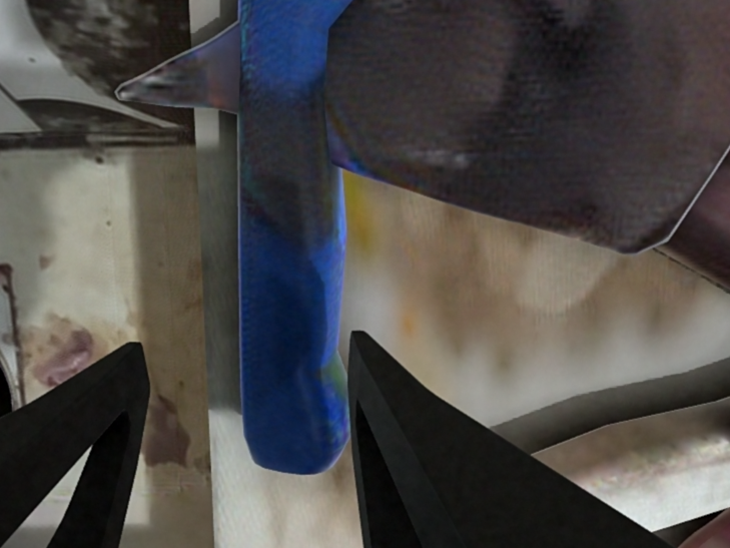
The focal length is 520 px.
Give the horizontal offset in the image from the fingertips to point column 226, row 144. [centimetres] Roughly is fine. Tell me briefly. Just about 1cm to the left.
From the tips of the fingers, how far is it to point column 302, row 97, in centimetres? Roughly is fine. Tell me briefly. 6cm, roughly.
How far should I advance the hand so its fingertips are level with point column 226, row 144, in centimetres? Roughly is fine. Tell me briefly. About 6cm, forward only.
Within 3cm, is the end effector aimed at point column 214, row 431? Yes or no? no
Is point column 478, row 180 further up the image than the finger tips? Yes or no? Yes.
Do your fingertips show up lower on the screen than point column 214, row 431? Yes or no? No.
